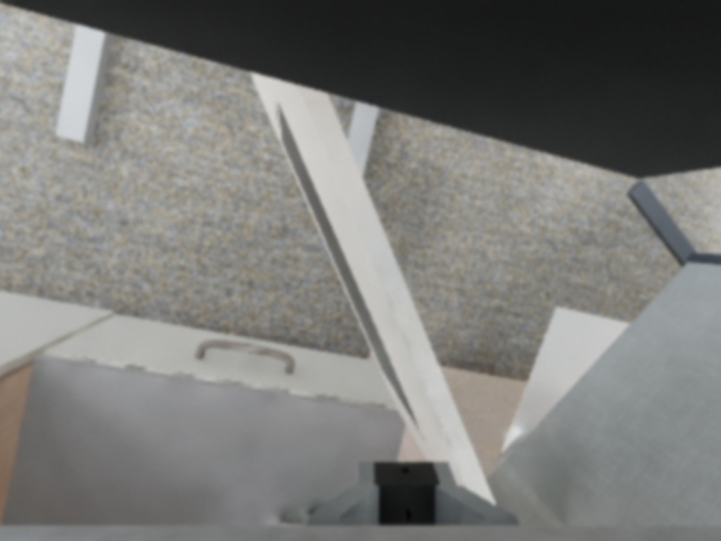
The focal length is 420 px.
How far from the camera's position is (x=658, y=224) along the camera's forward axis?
630 millimetres

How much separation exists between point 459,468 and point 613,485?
443mm

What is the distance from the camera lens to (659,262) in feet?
2.14

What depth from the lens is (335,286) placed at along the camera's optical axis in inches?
22.55

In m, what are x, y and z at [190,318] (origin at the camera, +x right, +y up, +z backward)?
(-0.217, -0.061, -0.547)

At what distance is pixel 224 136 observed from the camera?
1.744ft

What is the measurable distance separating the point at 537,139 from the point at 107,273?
1.941ft

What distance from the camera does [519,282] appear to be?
2.020ft

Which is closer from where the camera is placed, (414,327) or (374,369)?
(414,327)

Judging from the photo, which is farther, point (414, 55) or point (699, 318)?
point (699, 318)

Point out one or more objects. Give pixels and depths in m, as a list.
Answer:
- oven drawer (367, 389): 0.431 m
- oven door (404, 337): 0.149 m

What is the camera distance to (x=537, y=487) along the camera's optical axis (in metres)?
0.55

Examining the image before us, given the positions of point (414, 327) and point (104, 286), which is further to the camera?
point (104, 286)

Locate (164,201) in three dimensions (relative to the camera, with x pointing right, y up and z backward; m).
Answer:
(-0.241, 0.085, -0.529)

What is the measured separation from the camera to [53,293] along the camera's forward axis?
0.52m

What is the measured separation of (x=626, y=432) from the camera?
0.51m

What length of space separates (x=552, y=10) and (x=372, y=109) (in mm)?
558

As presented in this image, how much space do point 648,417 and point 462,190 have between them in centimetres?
37.0
